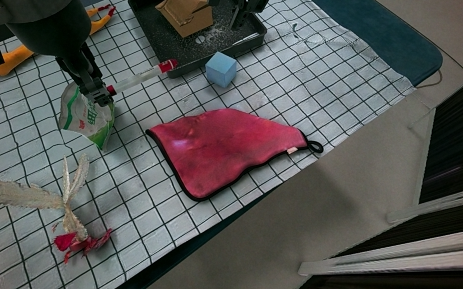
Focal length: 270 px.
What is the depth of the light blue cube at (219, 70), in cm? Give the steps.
Real size ≈ 6.9 cm
Opposite edges: (214, 82), (227, 56)
Apparent size = √((227 - 214)² + (82 - 56)²) = 29 px
Depth = focal length · real size / apparent size = 270 · 6.9 / 29 = 64.2 cm
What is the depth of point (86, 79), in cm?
30.9
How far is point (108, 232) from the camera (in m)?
0.482
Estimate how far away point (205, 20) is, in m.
0.697
